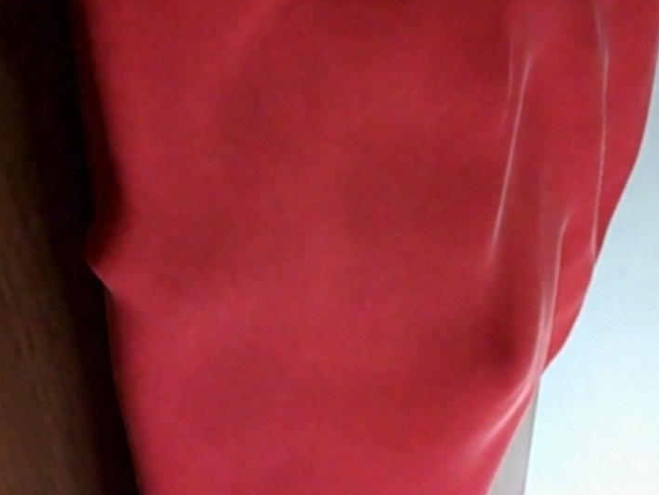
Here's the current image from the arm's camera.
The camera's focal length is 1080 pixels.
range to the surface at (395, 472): 15.5 cm.
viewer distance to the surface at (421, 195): 13.2 cm.
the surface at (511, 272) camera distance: 15.2 cm.
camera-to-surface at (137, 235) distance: 11.3 cm.
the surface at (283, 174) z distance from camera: 12.1 cm.
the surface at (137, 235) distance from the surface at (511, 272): 6.0 cm.
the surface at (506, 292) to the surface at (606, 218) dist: 7.1 cm.
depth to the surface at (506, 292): 15.0 cm.
